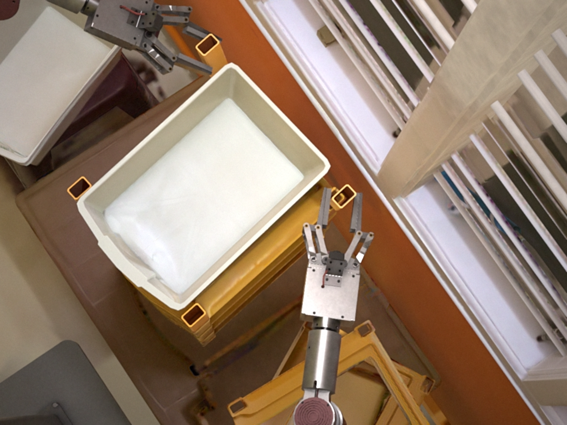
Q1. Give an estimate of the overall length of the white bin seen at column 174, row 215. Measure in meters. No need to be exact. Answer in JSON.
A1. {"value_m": 0.4}

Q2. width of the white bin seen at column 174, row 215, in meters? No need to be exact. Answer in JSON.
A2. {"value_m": 0.2}

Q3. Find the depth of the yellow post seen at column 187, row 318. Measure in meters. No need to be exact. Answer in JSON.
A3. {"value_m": 1.7}

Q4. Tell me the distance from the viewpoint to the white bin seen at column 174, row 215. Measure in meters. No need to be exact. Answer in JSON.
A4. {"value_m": 1.8}

